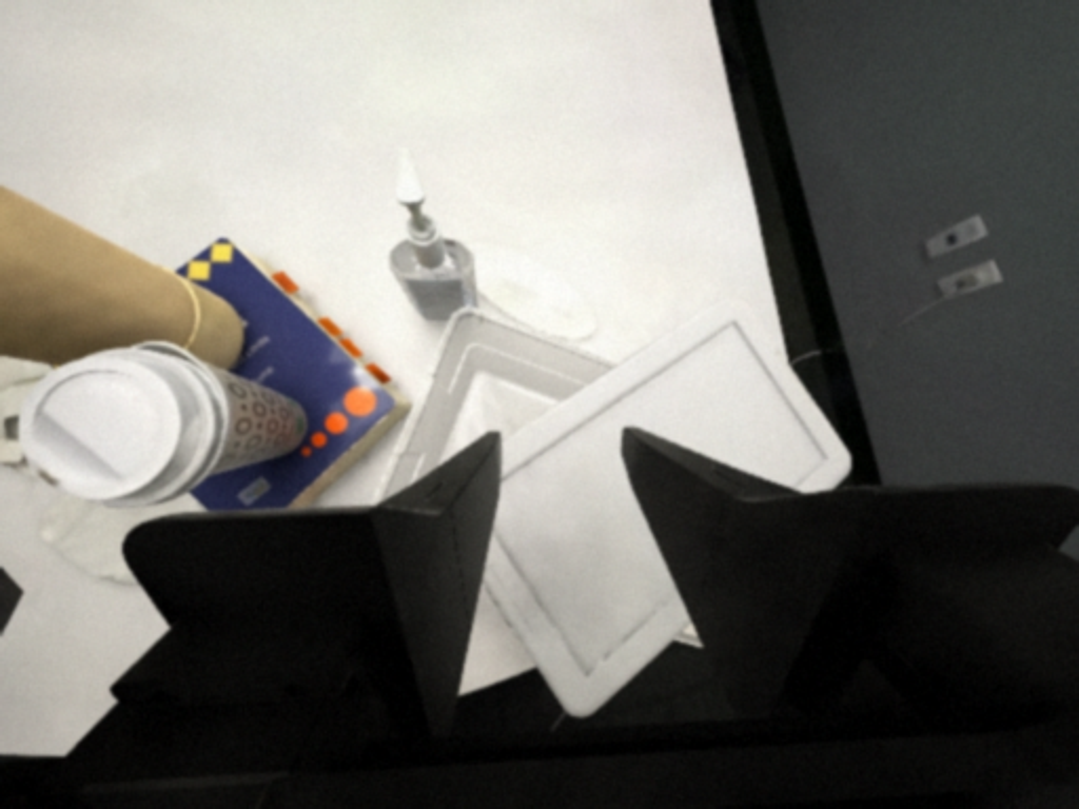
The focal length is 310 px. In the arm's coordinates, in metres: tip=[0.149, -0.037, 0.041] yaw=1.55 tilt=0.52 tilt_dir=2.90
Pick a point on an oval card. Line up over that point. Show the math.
Oval card: pixel (546, 300)
Spot straight below the gripper: (524, 444)
Gap right in the picture ~ 0.045 m
Gap up in the picture ~ 0.180 m
Picture right, in the arm's axes = (cos(yaw), sin(yaw)) = (cos(1.55), sin(1.55)) = (0.021, 1.000)
Picture up, in the arm's axes = (-sin(yaw), cos(yaw)) = (-1.000, 0.021)
Move = gap right * picture right + gap up * picture up = 0.045 * (0.021, 1.000) + 0.180 * (-1.000, 0.021) = (-0.179, 0.049) m
Target = tip + move = (0.149, -0.037) + (-0.179, 0.049) = (-0.030, 0.012) m
Length of the move = sqrt((-0.179)**2 + 0.049**2) = 0.186 m
Lined up to begin with (within 0.02 m)? 0.186 >= 0.02, so no
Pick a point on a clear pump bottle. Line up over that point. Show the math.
Clear pump bottle: pixel (422, 255)
Spot straight below the gripper: (524, 444)
Gap right in the picture ~ -0.079 m
Gap up in the picture ~ 0.154 m
Picture right, in the arm's axes = (cos(yaw), sin(yaw)) = (cos(1.55), sin(1.55)) = (0.021, 1.000)
Picture up, in the arm's axes = (-sin(yaw), cos(yaw)) = (-1.000, 0.021)
Move = gap right * picture right + gap up * picture up = -0.079 * (0.021, 1.000) + 0.154 * (-1.000, 0.021) = (-0.156, -0.076) m
Target = tip + move = (0.149, -0.037) + (-0.156, -0.076) = (-0.007, -0.113) m
Length of the move = sqrt((-0.156)**2 + (-0.076)**2) = 0.174 m
Lined up to begin with (within 0.02 m)? 0.174 >= 0.02, so no
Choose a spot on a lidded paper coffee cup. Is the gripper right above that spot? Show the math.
Lidded paper coffee cup: pixel (256, 439)
Spot straight below the gripper: (524, 444)
Gap right in the picture ~ -0.189 m
Gap up in the picture ~ 0.009 m
Picture right, in the arm's axes = (cos(yaw), sin(yaw)) = (cos(1.55), sin(1.55)) = (0.021, 1.000)
Picture up, in the arm's axes = (-sin(yaw), cos(yaw)) = (-1.000, 0.021)
Move = gap right * picture right + gap up * picture up = -0.189 * (0.021, 1.000) + 0.009 * (-1.000, 0.021) = (-0.013, -0.189) m
Target = tip + move = (0.149, -0.037) + (-0.013, -0.189) = (0.136, -0.226) m
Length of the move = sqrt((-0.013)**2 + (-0.189)**2) = 0.189 m
Lined up (within 0.02 m)? 0.189 >= 0.02, so no
